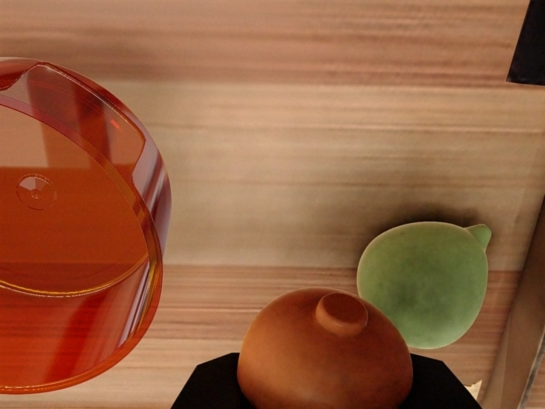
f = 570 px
distance from camera to pixel (290, 168), in cm? Answer in JSON.
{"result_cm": 16.4}
depth check: pixel (219, 220) vs the green toy fruit seen at (440, 258), which is farther
Answer in JSON.
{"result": "pixel (219, 220)"}
Find the depth of pixel (266, 198). Measure in cm. Answer in JSON.
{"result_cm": 16.9}
Tell me how far into the scene pixel (323, 90) sits, measured from the camera. Measure in cm. Answer in JSON.
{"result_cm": 15.4}
What's the depth to pixel (485, 272), in cm? Answer in JSON.
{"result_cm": 15.3}
What's the distance from my viewpoint to pixel (351, 74), in cm? Answer in JSON.
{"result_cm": 15.2}
Camera distance of pixel (389, 293), in cm? Answer in JSON.
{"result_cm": 14.8}
